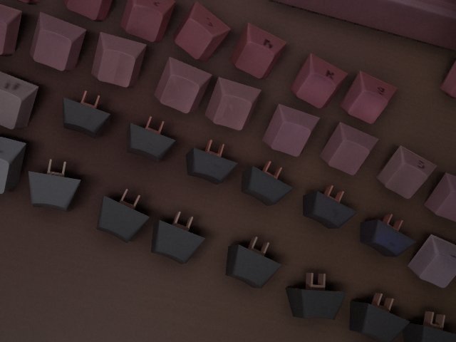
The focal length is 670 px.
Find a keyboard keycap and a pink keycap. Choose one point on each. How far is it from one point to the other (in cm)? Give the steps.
Keyboard keycap: at (62, 45), depth ≈ 25.4 cm
Pink keycap: at (202, 41), depth ≈ 27.2 cm
Difference in the image plane ≈ 5.3 cm
Depth difference = 27.2 - 25.4 = 1.8 cm
Straight-line distance = √(difference in the image plane² + depth difference²) = √(5.3² + 1.8²) = 5.6 cm
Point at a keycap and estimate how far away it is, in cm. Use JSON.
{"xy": [240, 261], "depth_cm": 24.8}
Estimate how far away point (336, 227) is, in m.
0.266
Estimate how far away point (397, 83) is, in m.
0.306
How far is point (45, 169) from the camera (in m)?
0.254
